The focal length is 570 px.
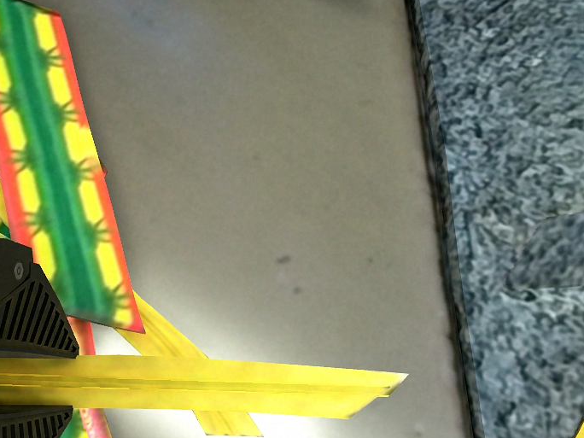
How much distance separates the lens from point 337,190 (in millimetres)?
318

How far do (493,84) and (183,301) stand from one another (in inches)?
8.43

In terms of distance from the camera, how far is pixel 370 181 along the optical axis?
325 millimetres

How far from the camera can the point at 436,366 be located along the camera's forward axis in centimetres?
30.3

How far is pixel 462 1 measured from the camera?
13.70 inches

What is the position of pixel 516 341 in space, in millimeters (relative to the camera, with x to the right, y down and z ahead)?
(116, 64, 296)

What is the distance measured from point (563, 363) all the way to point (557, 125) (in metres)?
0.130

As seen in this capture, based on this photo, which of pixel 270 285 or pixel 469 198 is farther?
pixel 469 198

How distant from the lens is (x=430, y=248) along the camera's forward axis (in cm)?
32.3

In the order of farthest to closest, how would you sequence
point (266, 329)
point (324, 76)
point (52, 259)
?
1. point (324, 76)
2. point (266, 329)
3. point (52, 259)

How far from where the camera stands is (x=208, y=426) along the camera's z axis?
0.263m

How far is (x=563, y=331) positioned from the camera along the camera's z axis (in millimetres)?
294

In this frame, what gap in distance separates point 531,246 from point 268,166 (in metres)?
0.148

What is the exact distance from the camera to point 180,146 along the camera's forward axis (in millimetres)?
302

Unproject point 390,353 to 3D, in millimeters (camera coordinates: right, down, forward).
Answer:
(52, 71, 299)

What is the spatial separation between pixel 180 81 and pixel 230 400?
187 mm

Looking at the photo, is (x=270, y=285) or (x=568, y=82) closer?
(x=270, y=285)

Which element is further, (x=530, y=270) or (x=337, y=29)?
(x=337, y=29)

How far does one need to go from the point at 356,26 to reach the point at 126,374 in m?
0.255

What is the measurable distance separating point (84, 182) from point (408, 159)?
0.592 feet

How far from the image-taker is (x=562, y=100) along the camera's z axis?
1.069ft

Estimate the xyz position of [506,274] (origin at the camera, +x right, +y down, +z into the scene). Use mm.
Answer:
(114, 30, 305)

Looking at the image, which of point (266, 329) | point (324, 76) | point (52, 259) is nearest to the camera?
point (52, 259)
